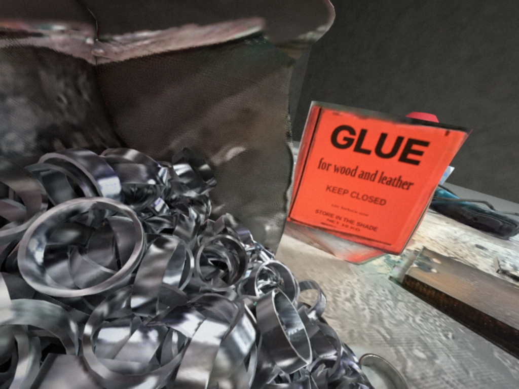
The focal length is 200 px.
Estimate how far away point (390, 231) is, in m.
0.35
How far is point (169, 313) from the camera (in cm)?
9.9
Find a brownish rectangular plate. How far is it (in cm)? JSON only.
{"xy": [491, 308], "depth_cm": 24.4}
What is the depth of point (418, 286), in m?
0.28
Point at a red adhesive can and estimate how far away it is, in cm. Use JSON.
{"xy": [360, 151], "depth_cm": 32.8}
